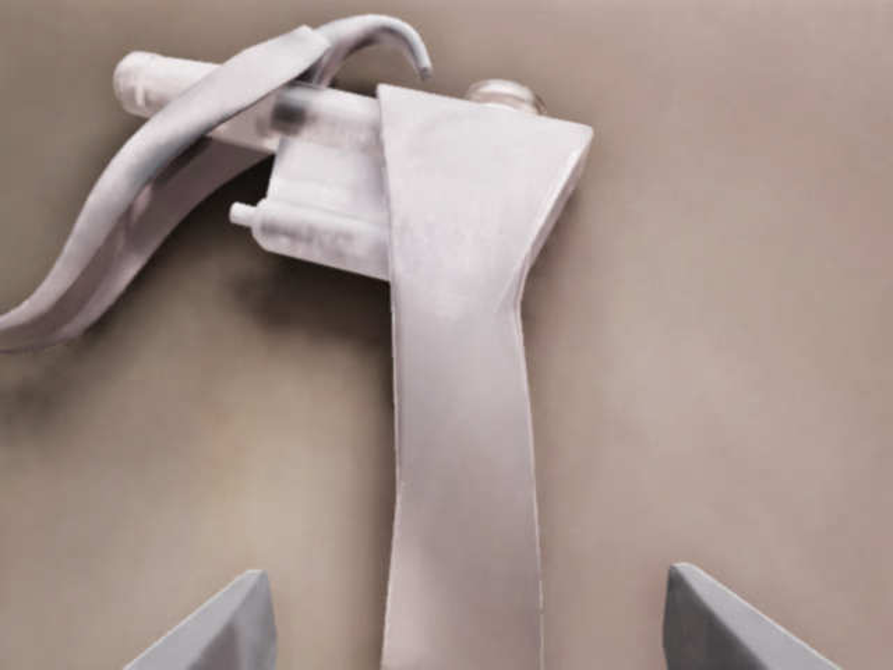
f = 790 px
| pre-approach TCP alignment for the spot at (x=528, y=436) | Right 0.9 centimetres / up 1.6 centimetres |
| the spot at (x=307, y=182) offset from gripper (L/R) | Left 2.8 centimetres |
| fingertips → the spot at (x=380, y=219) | 6.5 centimetres |
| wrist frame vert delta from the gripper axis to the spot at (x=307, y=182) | Up 4.8 centimetres |
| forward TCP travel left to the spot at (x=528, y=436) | 1.8 centimetres |
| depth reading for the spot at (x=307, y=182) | 14.0 centimetres |
